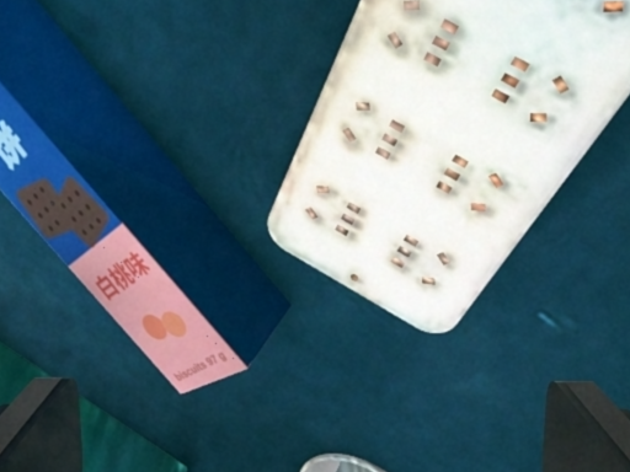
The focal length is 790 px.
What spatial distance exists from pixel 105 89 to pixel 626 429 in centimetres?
30.5

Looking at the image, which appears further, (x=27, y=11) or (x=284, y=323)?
(x=284, y=323)

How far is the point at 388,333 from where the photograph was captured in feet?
1.271

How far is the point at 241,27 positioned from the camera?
32.8 cm

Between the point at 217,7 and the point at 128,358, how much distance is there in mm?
244

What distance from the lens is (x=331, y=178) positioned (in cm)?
31.5

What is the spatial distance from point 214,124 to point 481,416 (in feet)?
0.631

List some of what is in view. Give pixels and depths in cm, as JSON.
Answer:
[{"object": "white power strip", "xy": [500, 130], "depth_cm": 27.6}]

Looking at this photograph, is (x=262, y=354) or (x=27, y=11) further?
(x=262, y=354)

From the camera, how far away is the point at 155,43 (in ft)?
1.145

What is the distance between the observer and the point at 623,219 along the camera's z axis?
308mm

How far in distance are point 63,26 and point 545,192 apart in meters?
0.231

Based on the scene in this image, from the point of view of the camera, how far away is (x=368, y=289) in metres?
0.338

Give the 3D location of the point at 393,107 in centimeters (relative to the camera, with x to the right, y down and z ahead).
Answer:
(2.8, -4.7, 28.7)

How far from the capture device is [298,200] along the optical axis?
327 millimetres

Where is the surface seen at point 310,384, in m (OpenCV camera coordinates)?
(-0.002, 0.081, 0.430)

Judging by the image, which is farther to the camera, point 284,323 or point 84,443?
point 84,443

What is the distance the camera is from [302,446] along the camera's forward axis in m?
0.462
